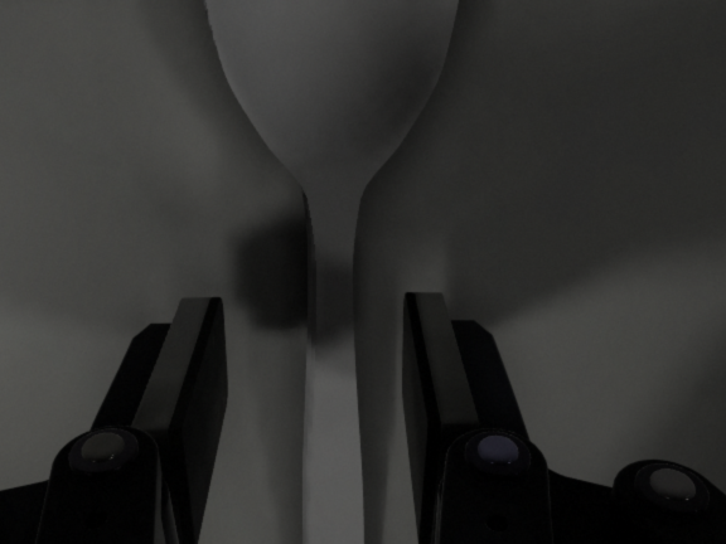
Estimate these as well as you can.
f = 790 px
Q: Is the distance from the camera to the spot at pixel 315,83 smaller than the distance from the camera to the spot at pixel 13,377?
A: yes
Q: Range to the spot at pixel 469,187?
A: about 13.6 centimetres
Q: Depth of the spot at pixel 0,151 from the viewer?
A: about 13.0 centimetres
